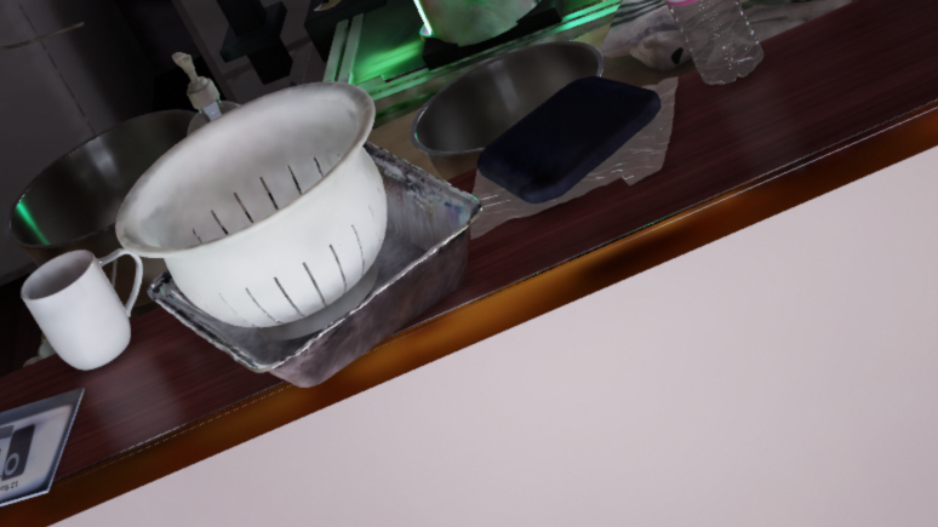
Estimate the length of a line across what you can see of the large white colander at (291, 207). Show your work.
Real span ~ 21.5 cm
Edge pixels: (177, 284), (369, 156)
Apparent span = sqrt((369 - 177)**2 + (284 - 156)**2) = 231 px
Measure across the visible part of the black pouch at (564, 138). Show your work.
Real span ~ 16.5 cm
Edge pixels: (502, 187), (633, 85)
Apparent span = sqrt((633 - 502)**2 + (187 - 85)**2) = 166 px
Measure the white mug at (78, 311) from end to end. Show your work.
Real span ~ 11.8 cm
Edge pixels: (43, 333), (142, 272)
Apparent span = sqrt((142 - 43)**2 + (333 - 272)**2) = 116 px
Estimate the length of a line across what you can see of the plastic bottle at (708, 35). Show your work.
Real span ~ 6.2 cm
Edge pixels: (687, 46), (747, 18)
Apparent span = sqrt((747 - 687)**2 + (46 - 18)**2) = 66 px
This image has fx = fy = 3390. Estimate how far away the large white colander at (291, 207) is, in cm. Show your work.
Distance from the camera = focal length * real span / apparent span = 3390 * 21.5 / 231 = 315.5 cm
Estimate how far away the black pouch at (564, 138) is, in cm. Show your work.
Distance from the camera = focal length * real span / apparent span = 3390 * 16.5 / 166 = 337.0 cm
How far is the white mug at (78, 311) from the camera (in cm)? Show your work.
Distance from the camera = focal length * real span / apparent span = 3390 * 11.8 / 116 = 344.8 cm
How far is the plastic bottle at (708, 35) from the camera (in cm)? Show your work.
Distance from the camera = focal length * real span / apparent span = 3390 * 6.2 / 66 = 318.5 cm
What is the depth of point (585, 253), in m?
3.074
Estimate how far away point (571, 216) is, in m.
3.143
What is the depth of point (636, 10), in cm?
369.4
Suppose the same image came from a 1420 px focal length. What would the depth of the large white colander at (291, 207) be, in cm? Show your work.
Distance from the camera = focal length * real span / apparent span = 1420 * 21.5 / 231 = 132.2 cm
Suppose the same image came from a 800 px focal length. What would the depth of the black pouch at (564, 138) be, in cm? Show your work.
Distance from the camera = focal length * real span / apparent span = 800 * 16.5 / 166 = 79.5 cm
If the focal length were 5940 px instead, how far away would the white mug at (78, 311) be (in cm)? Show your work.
Distance from the camera = focal length * real span / apparent span = 5940 * 11.8 / 116 = 604.2 cm
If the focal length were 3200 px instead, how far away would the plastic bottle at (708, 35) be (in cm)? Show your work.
Distance from the camera = focal length * real span / apparent span = 3200 * 6.2 / 66 = 300.6 cm
